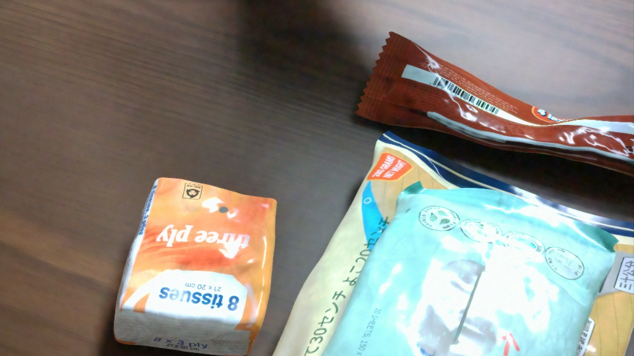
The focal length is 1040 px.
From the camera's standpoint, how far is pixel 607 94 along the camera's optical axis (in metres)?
0.542

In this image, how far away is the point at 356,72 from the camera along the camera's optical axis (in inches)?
21.36

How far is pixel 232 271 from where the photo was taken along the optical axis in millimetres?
395

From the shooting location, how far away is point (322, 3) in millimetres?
591

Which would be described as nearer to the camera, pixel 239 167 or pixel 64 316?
pixel 64 316

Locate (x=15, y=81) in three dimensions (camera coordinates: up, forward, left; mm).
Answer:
(48, 517, 151)

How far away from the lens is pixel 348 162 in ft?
1.598

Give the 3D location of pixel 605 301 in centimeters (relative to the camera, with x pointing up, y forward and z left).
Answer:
(-4.7, 39.1, -10.9)

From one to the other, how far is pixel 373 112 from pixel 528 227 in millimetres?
149

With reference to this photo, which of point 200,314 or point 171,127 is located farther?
point 171,127

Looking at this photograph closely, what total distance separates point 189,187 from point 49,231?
6.7 centimetres

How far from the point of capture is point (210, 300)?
385 mm

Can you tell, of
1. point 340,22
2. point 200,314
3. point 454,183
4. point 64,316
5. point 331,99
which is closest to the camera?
point 200,314

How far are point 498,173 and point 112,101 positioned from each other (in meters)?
0.191

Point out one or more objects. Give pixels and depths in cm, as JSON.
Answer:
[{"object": "red snack bar packet", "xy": [404, 88], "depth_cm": 50.5}, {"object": "orange tissue pack", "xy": [208, 259], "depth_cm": 39.6}]

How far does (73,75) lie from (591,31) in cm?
28.8

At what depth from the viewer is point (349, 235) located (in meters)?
0.402

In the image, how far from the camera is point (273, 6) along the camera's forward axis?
585 millimetres
